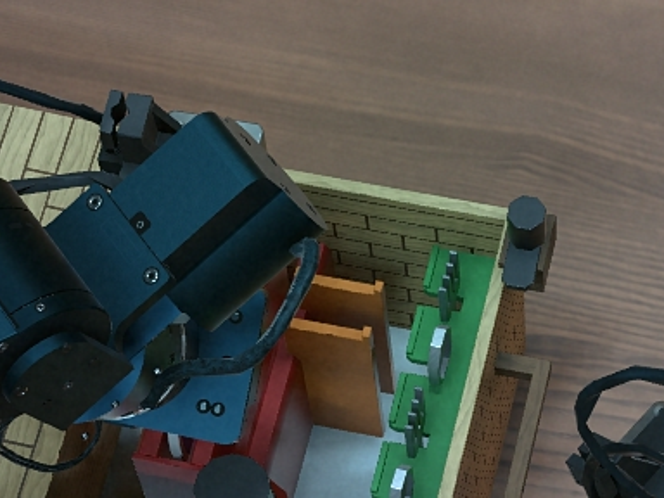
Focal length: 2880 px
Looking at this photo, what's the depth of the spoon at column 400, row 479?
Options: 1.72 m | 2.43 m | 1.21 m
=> 1.21 m
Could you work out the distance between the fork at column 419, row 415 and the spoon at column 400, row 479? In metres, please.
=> 0.04 m
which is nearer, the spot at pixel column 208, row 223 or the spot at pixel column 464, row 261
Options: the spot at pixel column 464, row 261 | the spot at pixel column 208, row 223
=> the spot at pixel column 208, row 223
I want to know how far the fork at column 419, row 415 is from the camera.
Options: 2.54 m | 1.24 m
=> 1.24 m
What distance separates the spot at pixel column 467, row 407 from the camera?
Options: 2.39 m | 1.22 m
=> 1.22 m
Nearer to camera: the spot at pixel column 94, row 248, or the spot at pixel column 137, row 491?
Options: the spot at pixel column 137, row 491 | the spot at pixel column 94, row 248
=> the spot at pixel column 94, row 248
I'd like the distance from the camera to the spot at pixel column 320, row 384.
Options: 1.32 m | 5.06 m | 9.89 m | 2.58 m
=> 1.32 m
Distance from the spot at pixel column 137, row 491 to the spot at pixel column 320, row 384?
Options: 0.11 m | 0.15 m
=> 0.11 m
